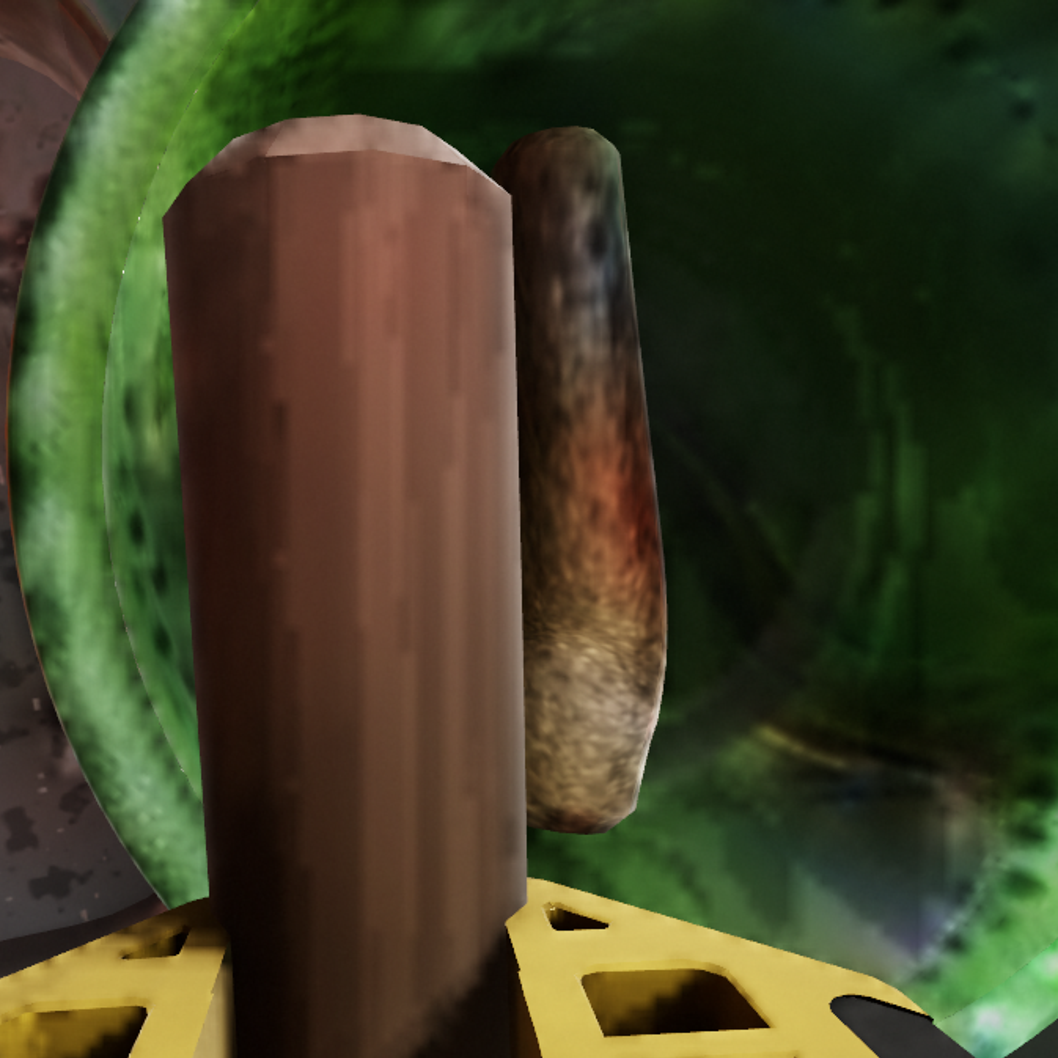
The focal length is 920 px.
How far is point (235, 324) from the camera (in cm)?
7.0
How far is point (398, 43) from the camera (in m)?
0.20
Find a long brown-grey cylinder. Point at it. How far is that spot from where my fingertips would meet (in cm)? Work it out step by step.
Where the fingertips would meet: at (372, 920), depth ≈ 9.0 cm
Long brown-grey cylinder: at (409, 901), depth ≈ 7.0 cm
Ahead = object depth − fingertip depth = 7.0 − 9.0 = -2.0 cm
Right of the fingertips ≈ 0.4 cm
Down from the fingertips ≈ -0.9 cm
Distance = √(ahead² + right² + down²) = √((-2.0)² + 0.4² + (-0.9)²) = 2.2 cm
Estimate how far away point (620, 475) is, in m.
0.22
